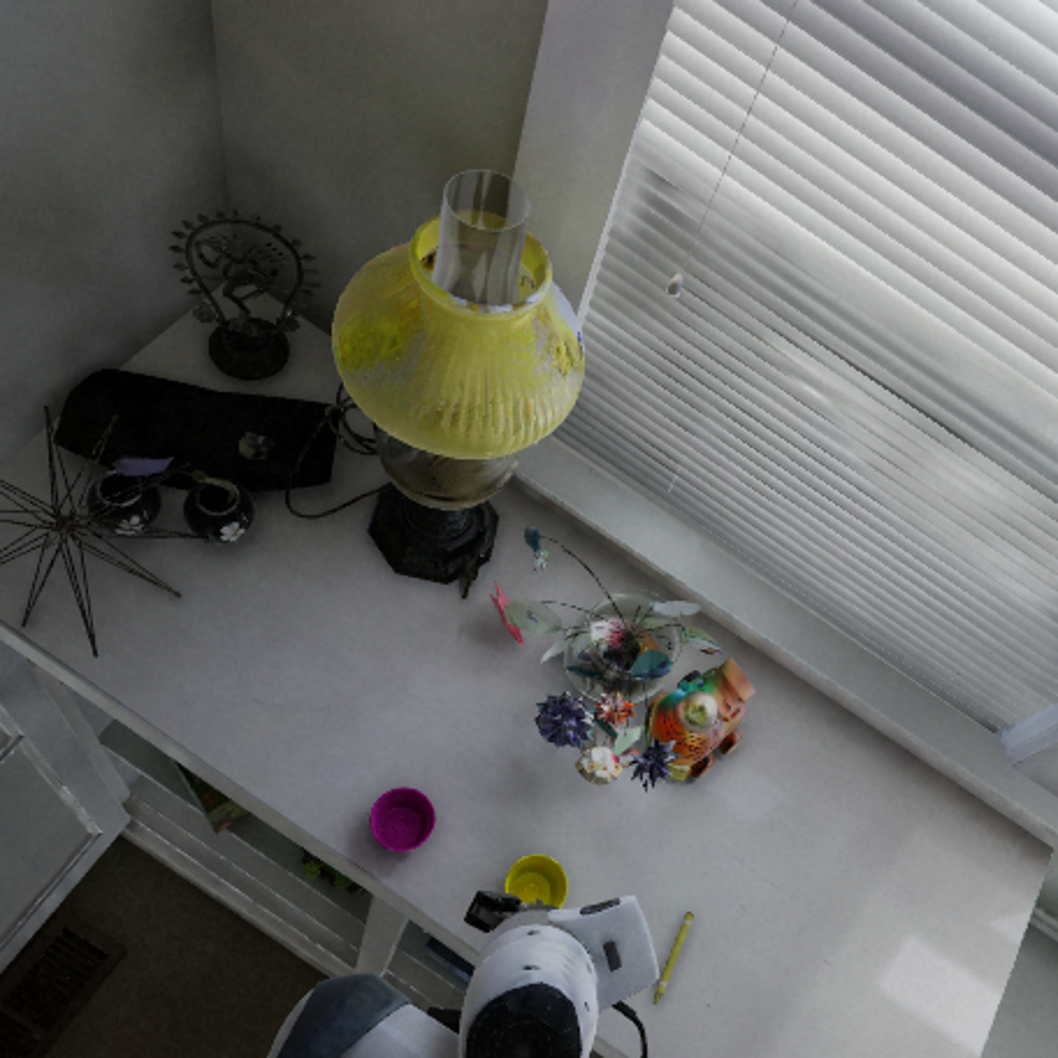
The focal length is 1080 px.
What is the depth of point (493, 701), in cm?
111.9
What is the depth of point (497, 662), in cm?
114.0
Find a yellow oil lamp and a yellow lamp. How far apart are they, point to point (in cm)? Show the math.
Yellow oil lamp: pixel (448, 546), depth ≈ 114.9 cm
Yellow lamp: pixel (493, 386), depth ≈ 82.3 cm
Difference in the image plane ≈ 15.5 cm
Depth difference = 114.9 − 82.3 = 32.6 cm
Total distance = √(difference in the image plane² + depth difference²) = √(15.5² + 32.6²) = 36.1 cm
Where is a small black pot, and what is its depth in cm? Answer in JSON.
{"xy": [203, 513], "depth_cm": 106.6}
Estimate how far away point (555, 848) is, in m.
1.070
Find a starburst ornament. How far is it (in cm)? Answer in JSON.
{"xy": [63, 525], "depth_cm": 96.7}
